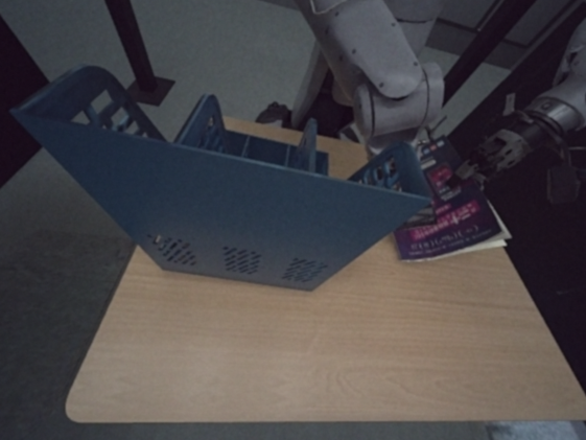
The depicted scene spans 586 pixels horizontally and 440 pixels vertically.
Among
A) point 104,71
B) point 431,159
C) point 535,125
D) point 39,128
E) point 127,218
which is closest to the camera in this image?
point 39,128

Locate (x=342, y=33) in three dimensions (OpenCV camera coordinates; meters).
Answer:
(0.065, -0.249, 0.266)

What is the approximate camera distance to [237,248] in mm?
232

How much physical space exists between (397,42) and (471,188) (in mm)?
309

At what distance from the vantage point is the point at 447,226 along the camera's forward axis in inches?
16.45

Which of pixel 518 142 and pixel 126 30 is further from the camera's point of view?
pixel 126 30

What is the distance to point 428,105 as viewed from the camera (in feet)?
0.861

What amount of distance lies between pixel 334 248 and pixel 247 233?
0.294 feet

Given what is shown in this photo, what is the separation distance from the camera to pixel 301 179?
0.429ft

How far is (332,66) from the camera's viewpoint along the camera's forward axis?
321 mm

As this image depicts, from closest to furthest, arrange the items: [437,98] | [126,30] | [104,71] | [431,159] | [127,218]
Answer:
[104,71]
[127,218]
[437,98]
[431,159]
[126,30]

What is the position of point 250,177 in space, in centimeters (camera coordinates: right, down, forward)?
(-2.8, -2.8, 13.2)

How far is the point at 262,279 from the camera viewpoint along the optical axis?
0.329 metres

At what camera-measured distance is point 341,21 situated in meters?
0.266

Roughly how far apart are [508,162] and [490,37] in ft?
4.615

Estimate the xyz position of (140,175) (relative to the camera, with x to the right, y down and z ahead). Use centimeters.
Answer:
(-10.6, -3.1, 13.8)

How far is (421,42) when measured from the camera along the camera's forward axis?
421mm

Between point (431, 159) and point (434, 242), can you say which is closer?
point (434, 242)

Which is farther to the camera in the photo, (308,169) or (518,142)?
(518,142)

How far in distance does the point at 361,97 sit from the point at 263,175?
22.9 centimetres

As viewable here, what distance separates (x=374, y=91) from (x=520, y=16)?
1649 millimetres

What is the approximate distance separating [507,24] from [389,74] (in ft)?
5.347

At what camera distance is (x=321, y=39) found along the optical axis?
309 mm
